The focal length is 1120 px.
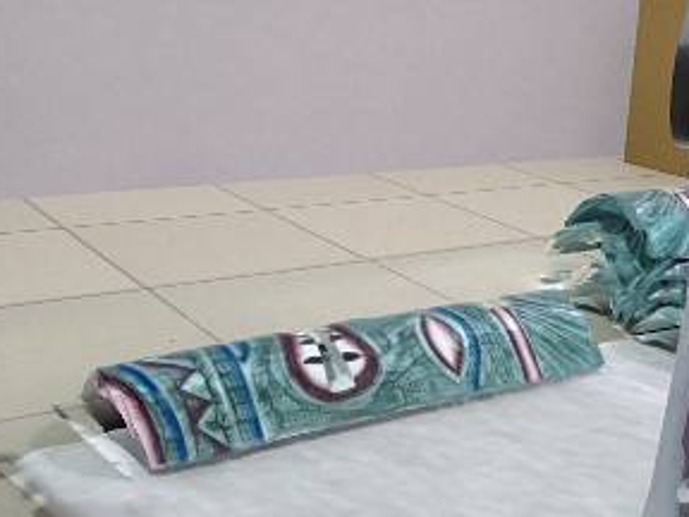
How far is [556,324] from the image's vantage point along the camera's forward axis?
1.131 meters

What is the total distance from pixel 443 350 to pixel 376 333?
67mm

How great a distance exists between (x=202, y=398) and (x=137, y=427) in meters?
0.058

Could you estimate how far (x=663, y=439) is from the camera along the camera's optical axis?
1.424 ft

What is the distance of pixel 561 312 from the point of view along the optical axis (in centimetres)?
114.5

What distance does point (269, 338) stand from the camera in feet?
3.303

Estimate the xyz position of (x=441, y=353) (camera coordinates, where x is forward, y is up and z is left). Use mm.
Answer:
(1053, -89, -91)

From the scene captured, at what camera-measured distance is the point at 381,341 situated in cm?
103.7

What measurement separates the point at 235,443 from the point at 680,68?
582mm

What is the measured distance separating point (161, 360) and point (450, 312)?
292 millimetres

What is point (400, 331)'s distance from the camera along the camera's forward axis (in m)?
1.053

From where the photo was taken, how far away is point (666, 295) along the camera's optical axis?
46.25 inches

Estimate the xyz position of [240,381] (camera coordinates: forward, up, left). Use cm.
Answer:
(95.6, -10.2, 8.5)

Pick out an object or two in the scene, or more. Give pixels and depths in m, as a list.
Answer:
- green mask panel (283,396): 0.964 m

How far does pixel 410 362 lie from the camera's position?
3.390ft
